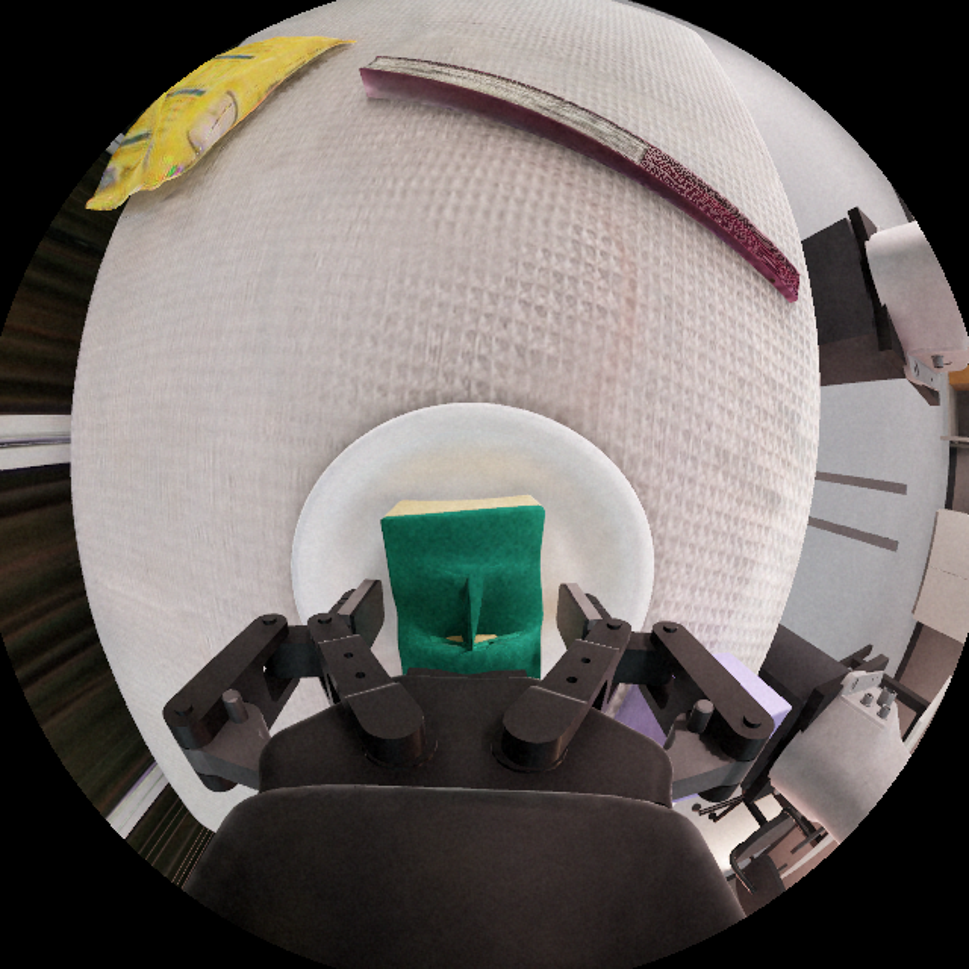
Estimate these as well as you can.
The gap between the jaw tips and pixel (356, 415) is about 98 mm.
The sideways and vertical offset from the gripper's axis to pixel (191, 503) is 164 mm left and 40 mm up.
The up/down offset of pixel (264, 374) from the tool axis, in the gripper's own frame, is 107 mm up.
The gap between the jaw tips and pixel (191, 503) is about 169 mm.
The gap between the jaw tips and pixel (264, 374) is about 150 mm.
